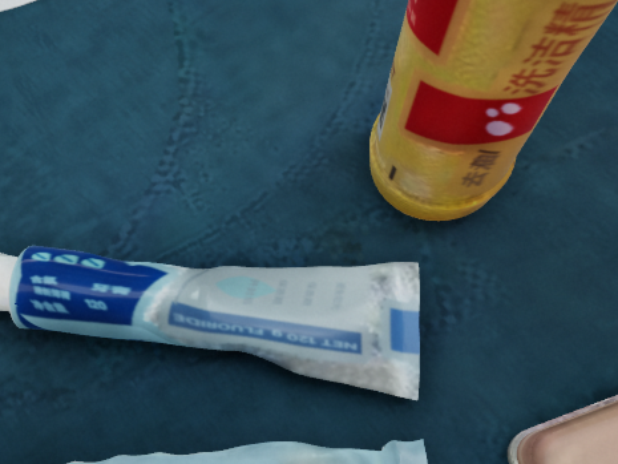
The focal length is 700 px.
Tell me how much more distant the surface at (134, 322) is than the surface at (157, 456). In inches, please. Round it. 2
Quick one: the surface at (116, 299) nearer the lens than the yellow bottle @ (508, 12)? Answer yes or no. No.
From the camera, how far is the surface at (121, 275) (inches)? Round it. 11
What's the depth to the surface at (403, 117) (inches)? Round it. 11
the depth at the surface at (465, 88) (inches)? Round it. 10
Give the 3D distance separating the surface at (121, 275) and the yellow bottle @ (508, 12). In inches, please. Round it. 7
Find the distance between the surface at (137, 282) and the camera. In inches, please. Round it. 11
